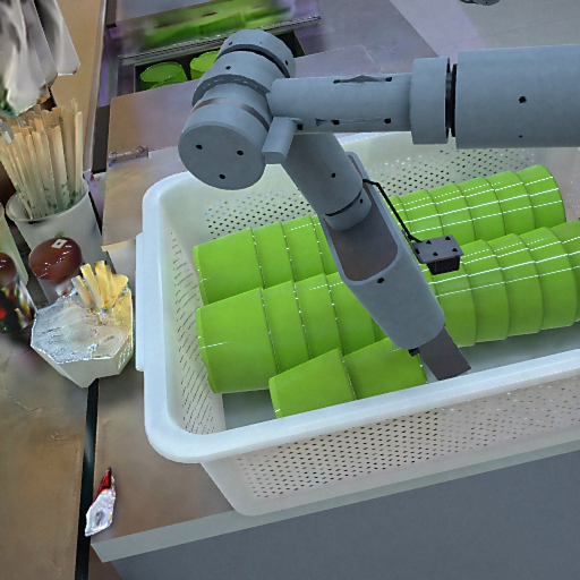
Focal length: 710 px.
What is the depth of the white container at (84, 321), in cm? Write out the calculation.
True span ≈ 13.1 cm
Edges: (54, 368), (130, 286)
Apparent span = √((130 − 54)² + (368 − 286)²) = 112 px
Distance from the camera = focal length × true span ÷ apparent span = 710 × 13.1 ÷ 112 = 83.0 cm
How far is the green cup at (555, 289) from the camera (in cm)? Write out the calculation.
True span ≈ 10.6 cm
Edges: (540, 227), (564, 326)
Apparent span = √((564 − 540)² + (326 − 227)²) = 102 px
Distance from the camera = focal length × true span ÷ apparent span = 710 × 10.6 ÷ 102 = 73.8 cm
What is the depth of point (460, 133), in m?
0.377
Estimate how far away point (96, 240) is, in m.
0.995
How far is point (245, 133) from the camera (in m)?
0.384
